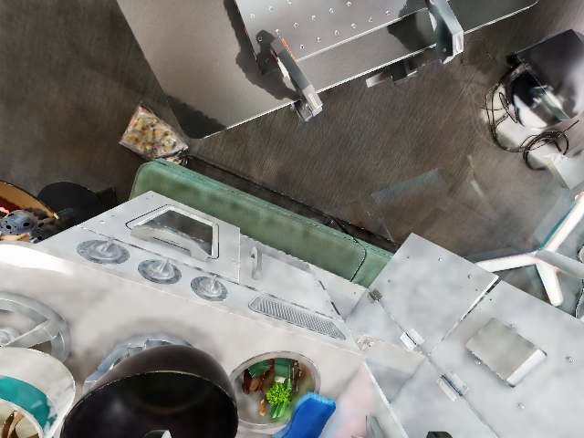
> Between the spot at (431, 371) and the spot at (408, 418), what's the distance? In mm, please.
Straight line: 118 millimetres.
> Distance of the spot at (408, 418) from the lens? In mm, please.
That's 540 millimetres.
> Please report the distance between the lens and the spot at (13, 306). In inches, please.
10.4 inches, roughly.
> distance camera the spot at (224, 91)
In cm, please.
Somewhere near 34.3 centimetres.
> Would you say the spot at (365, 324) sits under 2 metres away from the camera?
yes
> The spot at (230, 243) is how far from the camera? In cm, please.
The spot at (230, 243) sits about 56.0 centimetres away.
